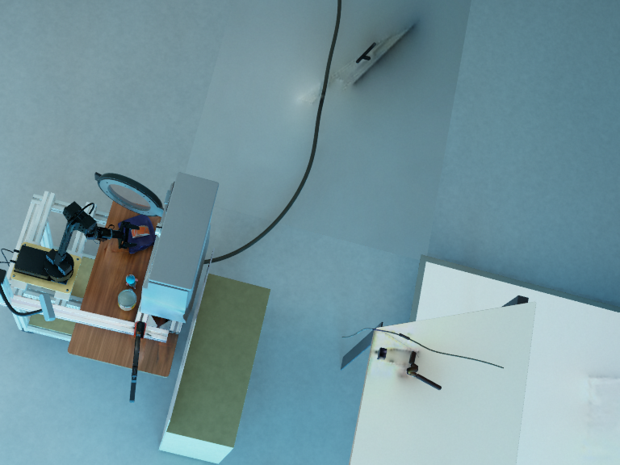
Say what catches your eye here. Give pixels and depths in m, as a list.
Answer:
- grey washing machine (190, 233): 3.148 m
- washing machine door (138, 200): 3.435 m
- large olive-green box (219, 347): 3.691 m

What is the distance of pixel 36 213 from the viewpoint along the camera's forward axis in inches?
141.46

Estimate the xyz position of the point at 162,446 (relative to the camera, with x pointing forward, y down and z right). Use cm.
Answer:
(397.6, 87.6, -60.2)

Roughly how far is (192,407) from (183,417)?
0.05 m

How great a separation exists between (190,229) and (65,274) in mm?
531

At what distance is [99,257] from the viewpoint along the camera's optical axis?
356.4 cm

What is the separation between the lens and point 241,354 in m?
3.70

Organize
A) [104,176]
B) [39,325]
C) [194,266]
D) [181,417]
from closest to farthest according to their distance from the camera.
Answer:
[194,266], [104,176], [181,417], [39,325]

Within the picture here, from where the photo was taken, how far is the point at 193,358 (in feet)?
12.01

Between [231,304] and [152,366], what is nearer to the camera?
[152,366]

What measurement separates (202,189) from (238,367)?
813 mm

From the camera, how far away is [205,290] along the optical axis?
12.314ft

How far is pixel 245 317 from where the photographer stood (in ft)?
12.30

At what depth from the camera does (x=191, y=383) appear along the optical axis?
11.906 ft

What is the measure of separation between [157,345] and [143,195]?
0.55 metres

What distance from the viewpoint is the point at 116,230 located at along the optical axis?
3.49 meters

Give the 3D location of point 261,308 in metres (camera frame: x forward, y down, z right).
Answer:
(3.771, 0.296, -0.189)

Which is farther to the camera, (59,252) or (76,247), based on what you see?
(76,247)
